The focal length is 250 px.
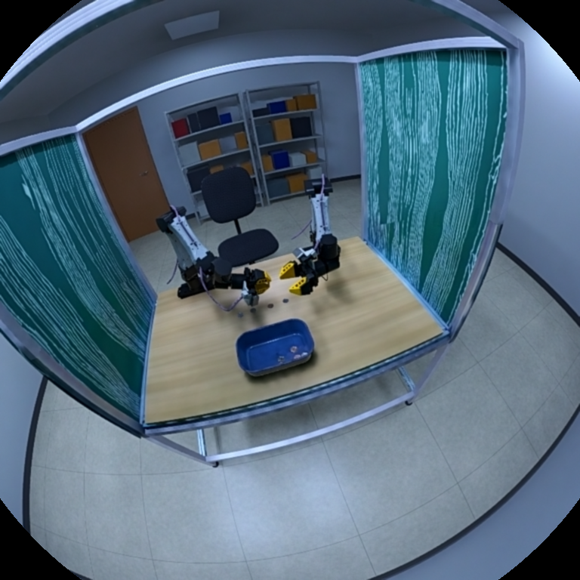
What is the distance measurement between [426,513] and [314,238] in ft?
5.082

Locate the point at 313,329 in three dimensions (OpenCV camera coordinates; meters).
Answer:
(0.085, 0.142, 0.869)

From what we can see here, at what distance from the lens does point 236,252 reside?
1.811 meters

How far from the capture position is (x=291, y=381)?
732 mm

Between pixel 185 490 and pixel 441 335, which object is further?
pixel 185 490

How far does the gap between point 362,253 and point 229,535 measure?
1664 mm

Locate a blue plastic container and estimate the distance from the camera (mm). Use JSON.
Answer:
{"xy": [270, 345], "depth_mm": 838}

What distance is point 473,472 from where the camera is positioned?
0.832 meters

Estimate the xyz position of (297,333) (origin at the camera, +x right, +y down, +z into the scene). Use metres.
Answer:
(0.028, 0.153, 0.858)

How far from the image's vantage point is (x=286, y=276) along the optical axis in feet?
2.741

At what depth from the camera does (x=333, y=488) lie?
0.984m

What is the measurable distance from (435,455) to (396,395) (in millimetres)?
458

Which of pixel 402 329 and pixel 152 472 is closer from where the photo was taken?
pixel 402 329

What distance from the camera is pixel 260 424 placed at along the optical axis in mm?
1321

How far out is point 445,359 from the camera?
4.660 ft

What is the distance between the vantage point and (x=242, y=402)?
696 mm

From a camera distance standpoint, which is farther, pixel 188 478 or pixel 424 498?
pixel 188 478

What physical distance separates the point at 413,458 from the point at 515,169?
4.546 feet
